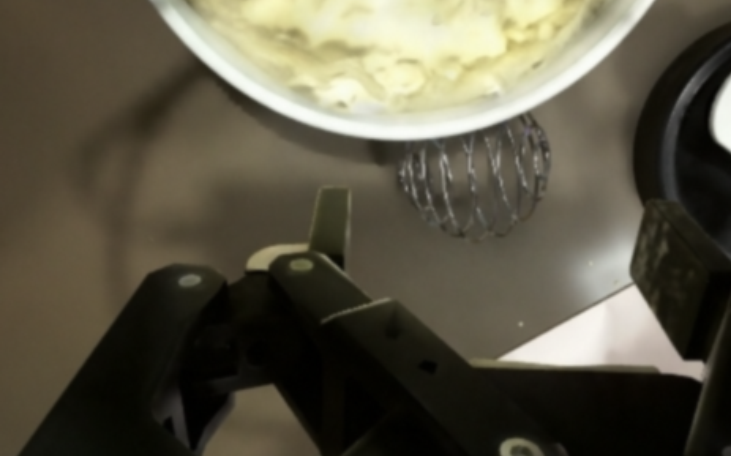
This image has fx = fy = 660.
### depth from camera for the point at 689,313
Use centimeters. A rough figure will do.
13

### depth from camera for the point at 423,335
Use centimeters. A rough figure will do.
9

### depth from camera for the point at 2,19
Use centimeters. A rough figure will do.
25

